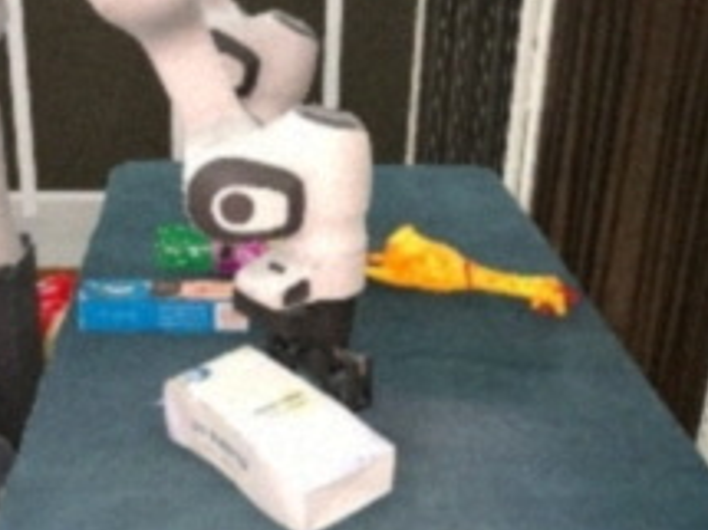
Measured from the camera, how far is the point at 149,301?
4.420 ft

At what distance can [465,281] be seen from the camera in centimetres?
149.1

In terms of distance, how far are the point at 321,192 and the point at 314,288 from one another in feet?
0.310

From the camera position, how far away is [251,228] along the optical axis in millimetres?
996

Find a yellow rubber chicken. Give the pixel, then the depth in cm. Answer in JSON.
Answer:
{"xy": [406, 255], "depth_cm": 150.7}

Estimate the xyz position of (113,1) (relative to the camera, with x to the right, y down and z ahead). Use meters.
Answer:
(-0.203, -0.222, 0.914)

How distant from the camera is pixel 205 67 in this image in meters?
1.055

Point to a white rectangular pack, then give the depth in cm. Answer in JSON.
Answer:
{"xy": [278, 439], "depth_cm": 101.7}

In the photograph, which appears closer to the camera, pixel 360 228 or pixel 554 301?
pixel 360 228

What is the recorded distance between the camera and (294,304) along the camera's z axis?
1.026 meters

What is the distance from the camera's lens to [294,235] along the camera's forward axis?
3.364ft

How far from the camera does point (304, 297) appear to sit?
1.029 meters

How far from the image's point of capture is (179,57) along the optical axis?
1.044m

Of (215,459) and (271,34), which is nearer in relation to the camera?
(215,459)

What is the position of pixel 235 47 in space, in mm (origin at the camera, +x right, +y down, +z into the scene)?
(-152, -277, 1383)

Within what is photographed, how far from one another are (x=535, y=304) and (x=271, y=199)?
23.39 inches

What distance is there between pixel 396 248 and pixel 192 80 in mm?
526

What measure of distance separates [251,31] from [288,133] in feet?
1.443
